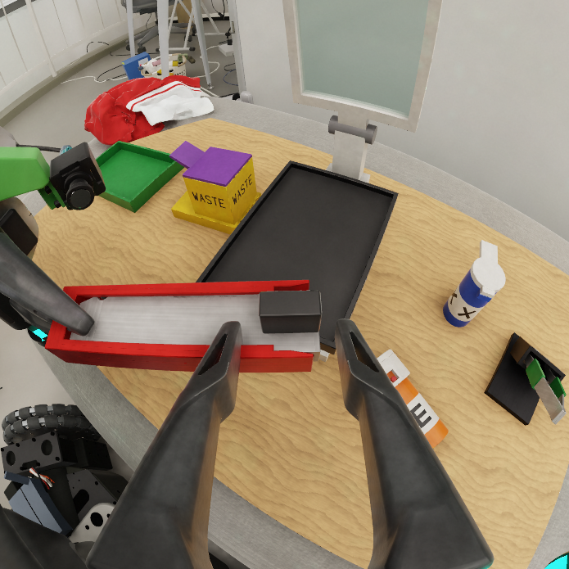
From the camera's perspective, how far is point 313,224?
20.2 cm

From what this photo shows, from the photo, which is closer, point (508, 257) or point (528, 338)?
point (528, 338)

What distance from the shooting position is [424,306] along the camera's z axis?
24.1cm

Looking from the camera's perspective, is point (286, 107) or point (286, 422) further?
point (286, 107)

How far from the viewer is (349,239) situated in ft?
0.640

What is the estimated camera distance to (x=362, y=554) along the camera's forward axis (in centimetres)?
14.8

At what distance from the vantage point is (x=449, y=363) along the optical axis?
21.4 cm

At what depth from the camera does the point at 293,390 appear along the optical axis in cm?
21.1

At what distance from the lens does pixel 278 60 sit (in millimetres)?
639

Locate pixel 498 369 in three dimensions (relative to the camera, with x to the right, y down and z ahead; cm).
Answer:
(16.4, 6.6, 20.3)

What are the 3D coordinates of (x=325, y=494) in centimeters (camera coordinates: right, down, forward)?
(2.6, 13.3, 17.2)

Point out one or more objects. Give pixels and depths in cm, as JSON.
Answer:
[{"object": "blue pot", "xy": [458, 305], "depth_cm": 21.4}, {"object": "tweezers", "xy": [554, 400], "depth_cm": 12.6}, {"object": "waste bin", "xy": [221, 174], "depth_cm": 24.5}, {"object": "long red box", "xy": [136, 353], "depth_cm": 9.6}]

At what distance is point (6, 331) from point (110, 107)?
0.725 metres

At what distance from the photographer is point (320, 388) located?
21.1 cm

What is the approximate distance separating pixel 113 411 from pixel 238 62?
2.773 ft

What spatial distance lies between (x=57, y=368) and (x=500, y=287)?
1.405 feet

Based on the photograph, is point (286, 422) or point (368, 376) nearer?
point (368, 376)

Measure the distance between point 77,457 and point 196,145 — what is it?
0.536 m
